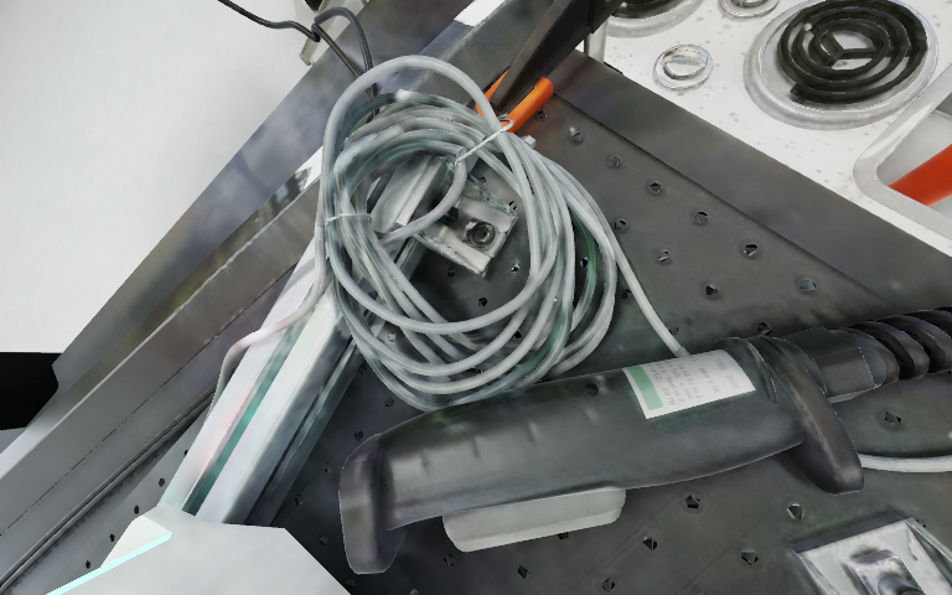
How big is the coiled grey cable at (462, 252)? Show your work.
Actual size ≈ 14.4 cm
Endpoints: (371, 69), (529, 385)
Size in pixels = √((529 - 371)² + (385 - 69)²) = 353 px
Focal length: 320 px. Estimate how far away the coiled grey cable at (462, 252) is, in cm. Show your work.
Distance from the camera = focal length × actual size / size in pixels = 320 × 14.4 / 353 = 13.1 cm
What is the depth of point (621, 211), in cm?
16.4
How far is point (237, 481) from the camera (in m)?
0.15
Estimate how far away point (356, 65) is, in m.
0.25
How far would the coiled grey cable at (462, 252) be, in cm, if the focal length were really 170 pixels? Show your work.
Distance from the camera = focal length × actual size / size in pixels = 170 × 14.4 / 353 = 6.9 cm
